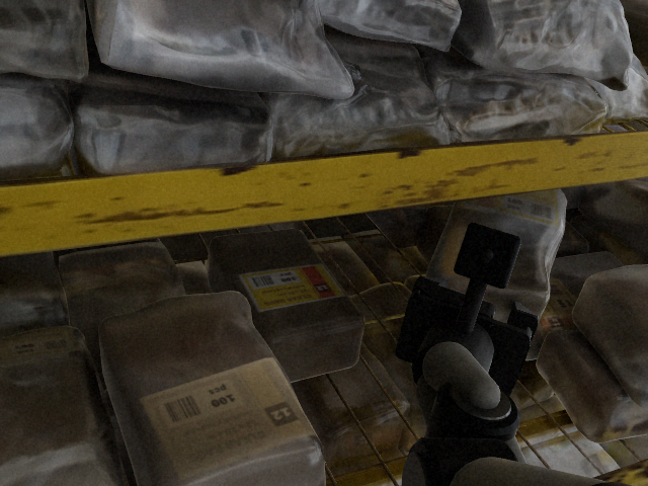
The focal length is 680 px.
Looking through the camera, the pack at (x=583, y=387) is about 66.3 centimetres away.
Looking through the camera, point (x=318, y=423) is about 73.0 centimetres away.
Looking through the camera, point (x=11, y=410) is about 41.4 centimetres away.
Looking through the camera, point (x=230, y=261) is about 71.8 centimetres away.
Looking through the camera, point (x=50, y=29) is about 34.7 centimetres away.
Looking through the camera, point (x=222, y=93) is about 41.3 centimetres away.
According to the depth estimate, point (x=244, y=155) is 41.0 centimetres from the camera.
